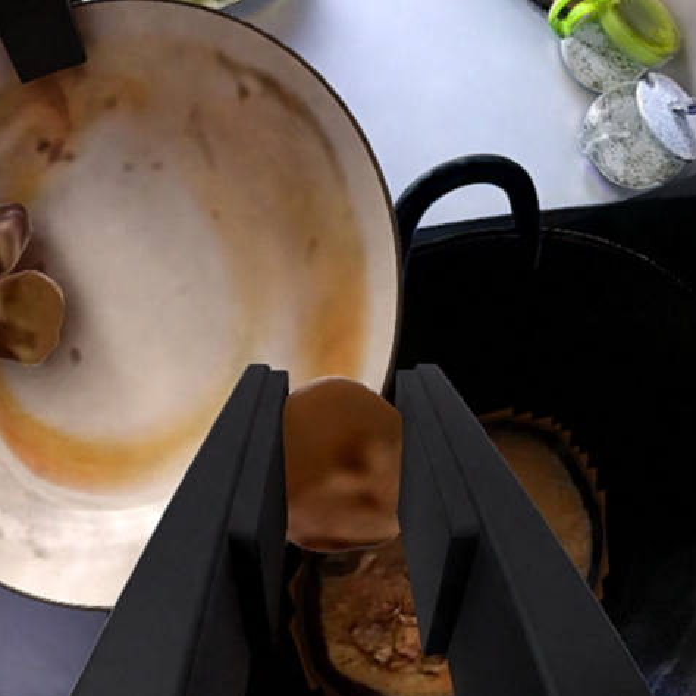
Question: What is the separation between the fingertips and the green lidded jar at (592, 31)?
A: 90.9 centimetres
B: 43.9 centimetres
C: 188.0 centimetres
Answer: B

Question: what correction lines the end effector up with the glass jar at (614, 144)? horizontal and vertical
A: left: 23.8 centimetres / down: 9.4 centimetres
B: right: 23.8 centimetres / up: 9.4 centimetres
C: right: 23.8 centimetres / down: 9.4 centimetres
D: left: 23.8 centimetres / up: 9.4 centimetres
Answer: B

Question: Tell me how far into the scene the glass jar at (614, 144) sits, measured from the camera.
A: 45.5 centimetres
B: 31.9 centimetres
C: 22.3 centimetres
D: 65.0 centimetres
Answer: B

